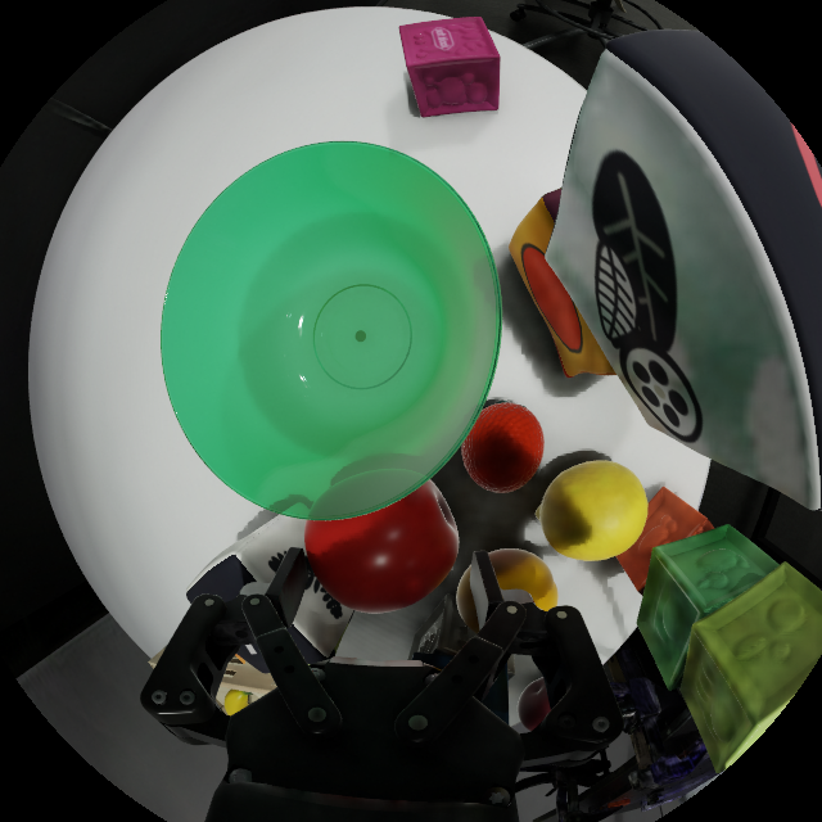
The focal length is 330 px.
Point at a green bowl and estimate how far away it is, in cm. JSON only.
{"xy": [355, 409], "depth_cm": 18.9}
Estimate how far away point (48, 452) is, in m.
0.330
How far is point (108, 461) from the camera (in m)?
0.269
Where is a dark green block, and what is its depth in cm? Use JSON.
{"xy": [667, 601], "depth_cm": 10.2}
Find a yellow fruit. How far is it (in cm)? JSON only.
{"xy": [577, 523], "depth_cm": 13.3}
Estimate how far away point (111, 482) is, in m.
0.274
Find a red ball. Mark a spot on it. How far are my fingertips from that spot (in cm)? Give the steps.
Where the fingertips would meet: at (389, 552), depth: about 15.9 cm
Red ball: at (495, 456), depth: about 13.8 cm
Forward = object depth - fingertip depth = 13.8 - 15.9 = -2.1 cm
Right of the fingertips: about 4.8 cm
Down from the fingertips: about -5.3 cm
Distance = sqrt(forward^2 + right^2 + down^2) = sqrt((-2.1)^2 + 4.8^2 + (-5.3)^2) = 7.5 cm
